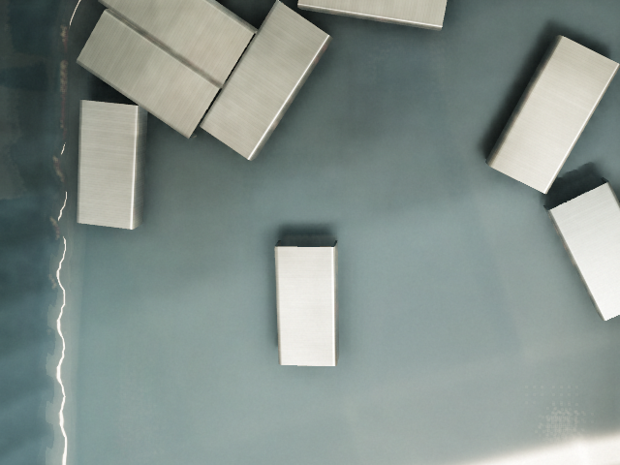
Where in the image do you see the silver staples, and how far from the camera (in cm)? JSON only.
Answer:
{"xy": [314, 286], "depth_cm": 15.6}

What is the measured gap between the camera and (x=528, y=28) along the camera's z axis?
0.478 feet

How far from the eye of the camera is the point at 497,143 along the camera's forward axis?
14.9 centimetres

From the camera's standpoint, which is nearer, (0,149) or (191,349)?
(0,149)

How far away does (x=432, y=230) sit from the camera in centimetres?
15.7

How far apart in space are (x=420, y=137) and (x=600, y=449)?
3.13 inches

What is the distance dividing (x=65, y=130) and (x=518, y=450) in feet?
0.40

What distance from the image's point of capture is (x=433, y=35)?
0.15m

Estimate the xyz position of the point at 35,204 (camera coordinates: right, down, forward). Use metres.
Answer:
(-0.059, -0.006, 0.159)

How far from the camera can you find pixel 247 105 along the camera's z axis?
0.491 ft

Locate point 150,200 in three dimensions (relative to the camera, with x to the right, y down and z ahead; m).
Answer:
(-0.035, -0.007, 0.163)

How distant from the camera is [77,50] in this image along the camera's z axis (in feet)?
0.52

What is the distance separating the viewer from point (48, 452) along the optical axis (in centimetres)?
17.7

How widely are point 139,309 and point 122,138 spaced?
4.0 cm

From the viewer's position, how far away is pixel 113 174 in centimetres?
15.6

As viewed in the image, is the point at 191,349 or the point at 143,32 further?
the point at 191,349

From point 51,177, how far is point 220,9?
2.07 inches
